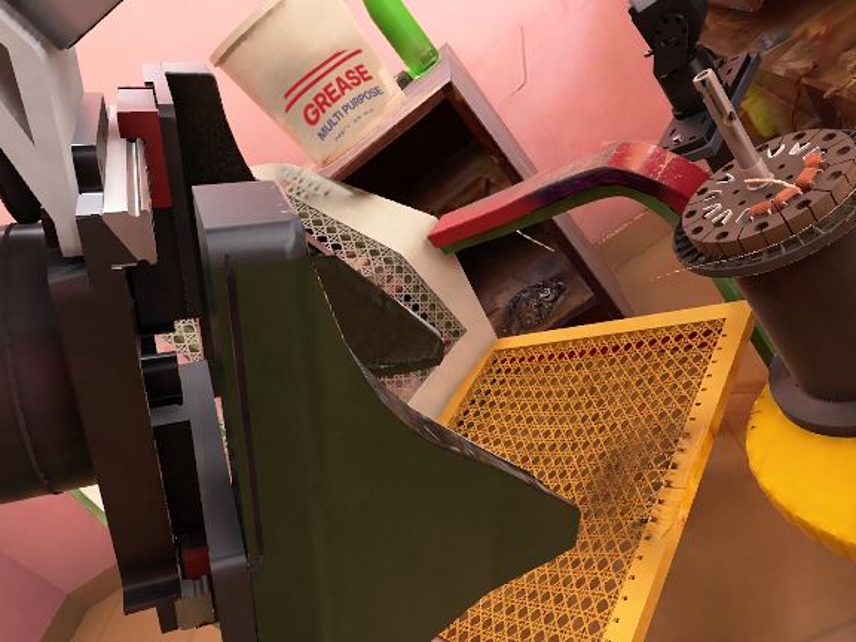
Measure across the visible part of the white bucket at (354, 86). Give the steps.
Real size ~ 23.9 cm
Edge pixels: (269, 115), (359, 25)
Size in pixels = sqrt((359 - 269)**2 + (115 - 25)**2) = 127 px
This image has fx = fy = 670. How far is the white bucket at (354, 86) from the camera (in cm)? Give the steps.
Distance from the camera = focal length * real size / size in pixels = 670 * 23.9 / 127 = 126.1 cm
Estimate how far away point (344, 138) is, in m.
1.246
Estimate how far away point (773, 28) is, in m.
1.371
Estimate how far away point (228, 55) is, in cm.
117.9
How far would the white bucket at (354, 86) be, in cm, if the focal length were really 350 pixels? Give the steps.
Distance from the camera = focal length * real size / size in pixels = 350 * 23.9 / 127 = 65.9 cm
